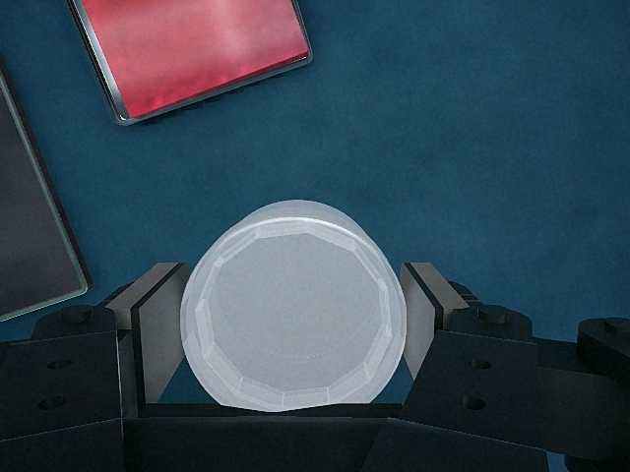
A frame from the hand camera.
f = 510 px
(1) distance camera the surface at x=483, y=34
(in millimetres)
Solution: That's 184 mm.
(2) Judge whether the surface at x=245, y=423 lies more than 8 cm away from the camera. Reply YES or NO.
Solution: NO
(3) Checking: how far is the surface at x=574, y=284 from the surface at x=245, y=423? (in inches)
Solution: I'd say 7.1 in.
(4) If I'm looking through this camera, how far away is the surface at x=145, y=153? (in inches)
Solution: About 7.5 in from the camera.
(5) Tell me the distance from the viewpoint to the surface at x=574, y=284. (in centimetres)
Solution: Approximately 20.0 cm.
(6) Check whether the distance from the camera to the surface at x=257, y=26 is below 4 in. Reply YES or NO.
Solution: NO
